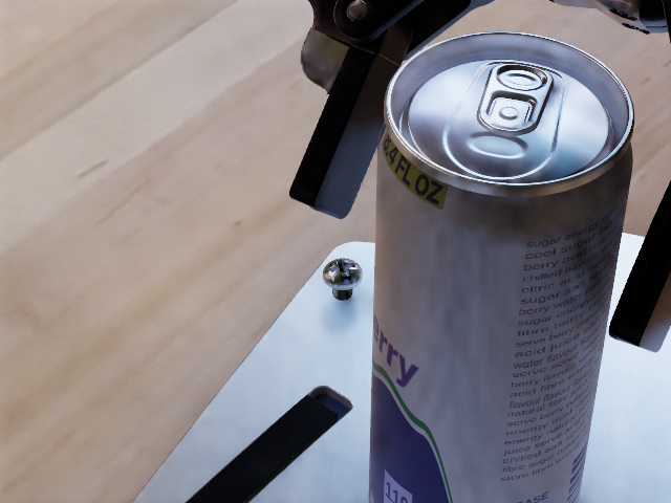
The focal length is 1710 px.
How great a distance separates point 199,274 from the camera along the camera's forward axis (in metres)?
0.535

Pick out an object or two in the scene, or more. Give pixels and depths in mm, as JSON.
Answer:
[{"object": "can", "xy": [448, 413], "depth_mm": 377}]

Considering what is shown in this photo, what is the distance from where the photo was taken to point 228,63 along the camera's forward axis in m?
0.613

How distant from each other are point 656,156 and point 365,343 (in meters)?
0.147

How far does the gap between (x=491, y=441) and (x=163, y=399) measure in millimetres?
144

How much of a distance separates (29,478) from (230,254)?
10.4 cm

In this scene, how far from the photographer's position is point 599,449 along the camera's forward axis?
0.457m

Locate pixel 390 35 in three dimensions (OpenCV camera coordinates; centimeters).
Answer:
(1.2, -4.9, 38.7)

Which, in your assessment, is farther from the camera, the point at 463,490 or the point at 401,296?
the point at 463,490

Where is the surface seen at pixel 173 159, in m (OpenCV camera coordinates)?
(-0.054, -0.031, 0.574)

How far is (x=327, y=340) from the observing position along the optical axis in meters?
0.486

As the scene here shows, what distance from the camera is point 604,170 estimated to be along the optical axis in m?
0.336

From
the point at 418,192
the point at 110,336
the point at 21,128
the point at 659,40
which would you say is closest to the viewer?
the point at 418,192

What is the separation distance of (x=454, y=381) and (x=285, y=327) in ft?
0.416

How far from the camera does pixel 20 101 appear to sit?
1.957 feet

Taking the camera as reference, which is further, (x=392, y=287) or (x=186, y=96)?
(x=186, y=96)

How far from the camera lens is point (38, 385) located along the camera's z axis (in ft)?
1.643

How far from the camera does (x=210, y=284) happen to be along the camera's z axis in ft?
1.743
